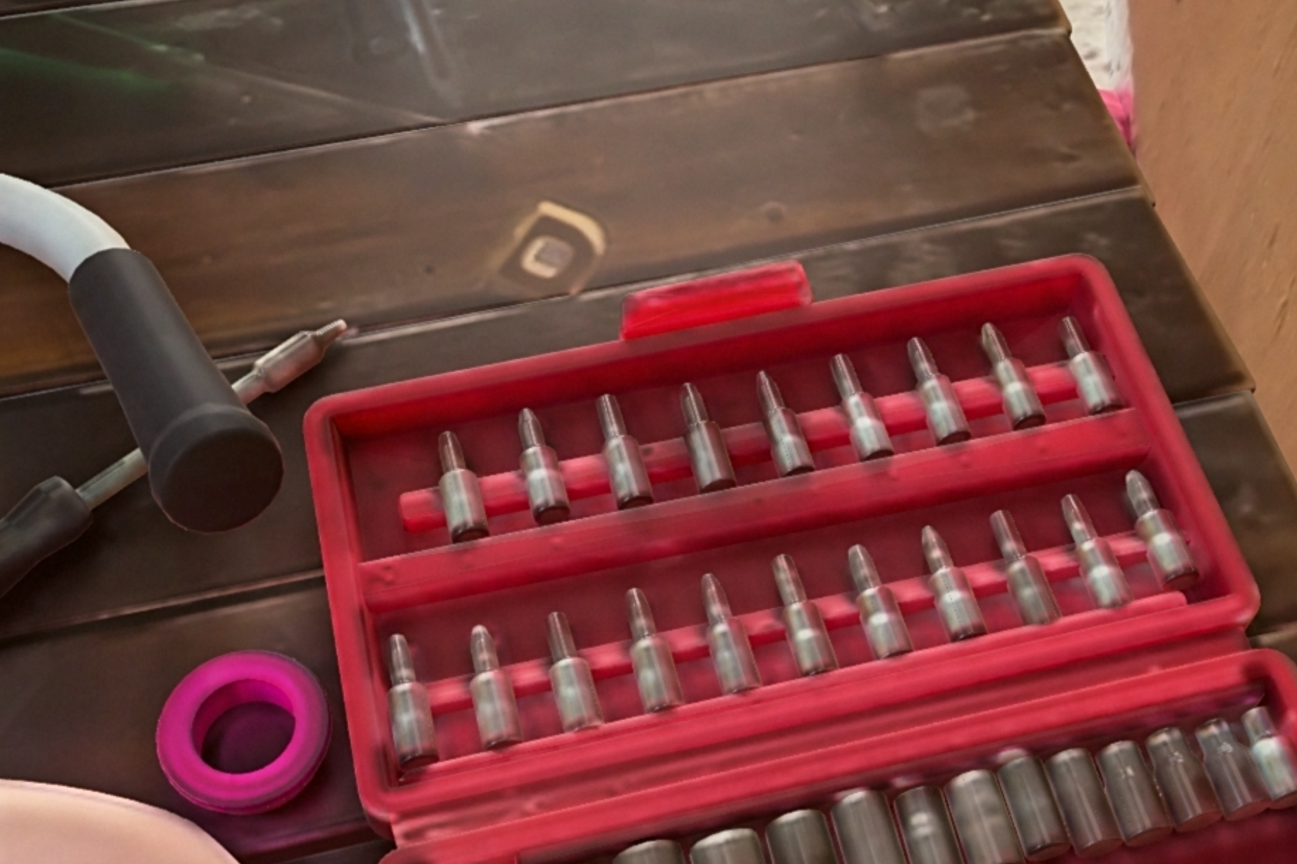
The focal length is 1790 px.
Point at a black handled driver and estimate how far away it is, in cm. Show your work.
Position in the image: (37, 535)
Edge pixels: (39, 484), (79, 535)
Span in the image = sqrt((79 - 39)^2 + (535 - 484)^2) = 65 px
Real span: about 1.7 cm
Depth = focal length * real span / span in the image = 1790 * 1.7 / 65 = 46.8 cm
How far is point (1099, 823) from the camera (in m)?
0.438
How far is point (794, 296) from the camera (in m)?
0.520
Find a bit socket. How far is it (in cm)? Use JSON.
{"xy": [566, 678], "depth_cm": 45.5}
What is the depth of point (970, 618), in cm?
47.0
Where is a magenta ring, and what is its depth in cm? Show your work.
Position in the image: (286, 775)
Edge pixels: (157, 732), (330, 732)
Span in the image = 330 - 157 = 173 px
Real span: about 4.3 cm
Depth = focal length * real span / span in the image = 1790 * 4.3 / 173 = 44.5 cm
